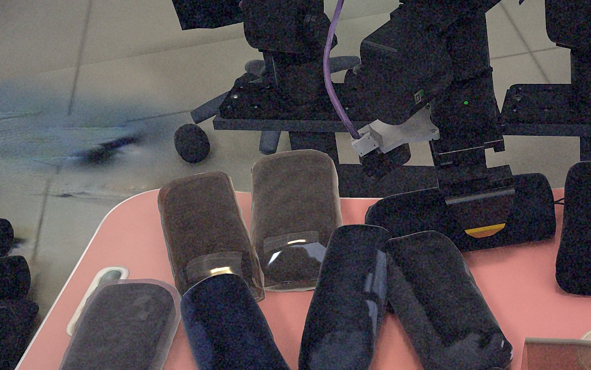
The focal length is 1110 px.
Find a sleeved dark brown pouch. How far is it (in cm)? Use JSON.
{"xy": [284, 239], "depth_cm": 99.4}
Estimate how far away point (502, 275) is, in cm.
99.6
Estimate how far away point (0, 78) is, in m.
2.138
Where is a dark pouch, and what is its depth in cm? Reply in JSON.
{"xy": [342, 323], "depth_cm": 88.2}
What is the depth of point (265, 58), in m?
1.682
